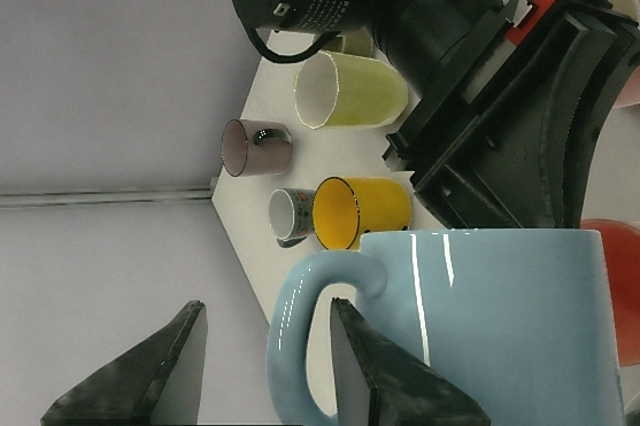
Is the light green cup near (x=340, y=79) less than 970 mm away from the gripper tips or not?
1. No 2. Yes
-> 2
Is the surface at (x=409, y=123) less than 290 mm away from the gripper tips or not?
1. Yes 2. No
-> 1
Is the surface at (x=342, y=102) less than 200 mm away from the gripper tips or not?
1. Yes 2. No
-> 2
